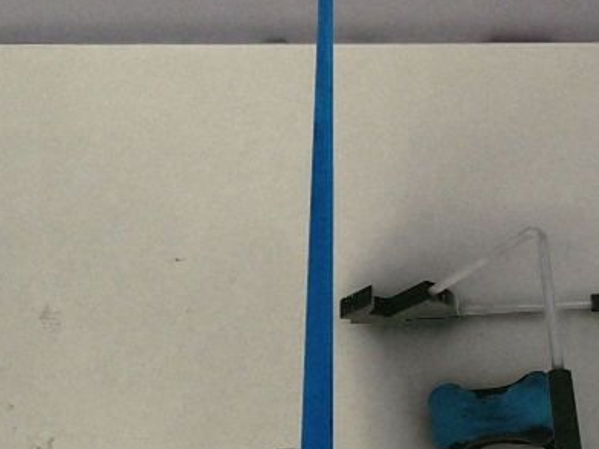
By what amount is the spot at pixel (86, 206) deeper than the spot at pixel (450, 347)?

12.5 cm.

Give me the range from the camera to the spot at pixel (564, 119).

48.7 cm.

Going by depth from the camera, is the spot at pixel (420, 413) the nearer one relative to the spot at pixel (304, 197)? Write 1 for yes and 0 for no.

1

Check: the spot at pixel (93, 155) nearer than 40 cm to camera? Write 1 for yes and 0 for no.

0

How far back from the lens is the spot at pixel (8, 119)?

62.0 cm.

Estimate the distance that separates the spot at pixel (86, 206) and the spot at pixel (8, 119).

13.6 cm.

